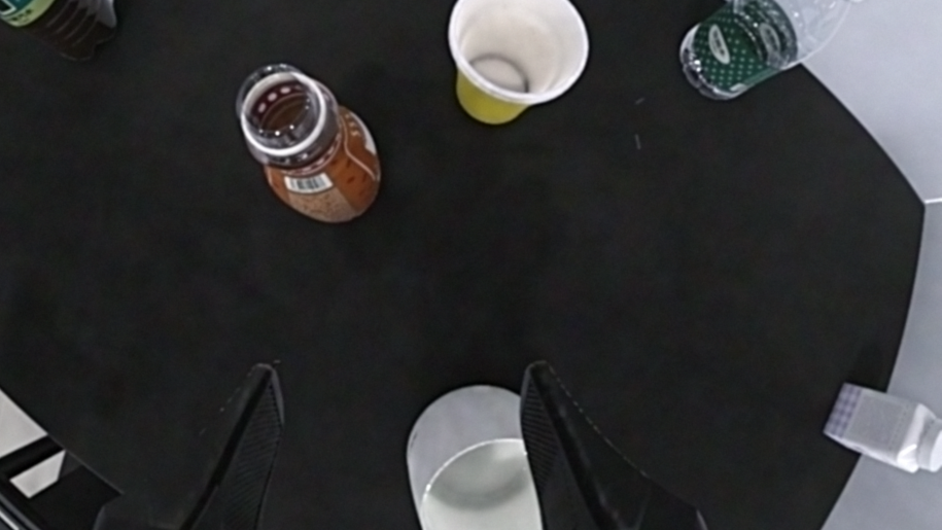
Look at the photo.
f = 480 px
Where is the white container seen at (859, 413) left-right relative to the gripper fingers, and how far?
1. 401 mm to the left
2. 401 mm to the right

2

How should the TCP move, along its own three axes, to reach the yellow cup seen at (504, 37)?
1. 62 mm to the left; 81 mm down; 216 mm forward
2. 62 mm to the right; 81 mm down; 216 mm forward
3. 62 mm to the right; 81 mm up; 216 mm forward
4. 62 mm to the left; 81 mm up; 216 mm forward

3

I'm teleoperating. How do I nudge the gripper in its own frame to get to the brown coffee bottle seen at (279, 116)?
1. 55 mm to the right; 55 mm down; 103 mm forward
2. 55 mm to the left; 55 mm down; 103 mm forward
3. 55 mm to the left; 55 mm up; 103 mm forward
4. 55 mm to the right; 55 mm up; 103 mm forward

3

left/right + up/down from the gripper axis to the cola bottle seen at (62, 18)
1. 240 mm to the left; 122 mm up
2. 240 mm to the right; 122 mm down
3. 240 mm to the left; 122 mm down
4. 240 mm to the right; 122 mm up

1

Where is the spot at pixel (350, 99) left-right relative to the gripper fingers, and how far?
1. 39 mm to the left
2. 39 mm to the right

1

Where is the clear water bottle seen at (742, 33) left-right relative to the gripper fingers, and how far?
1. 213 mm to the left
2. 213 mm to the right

2

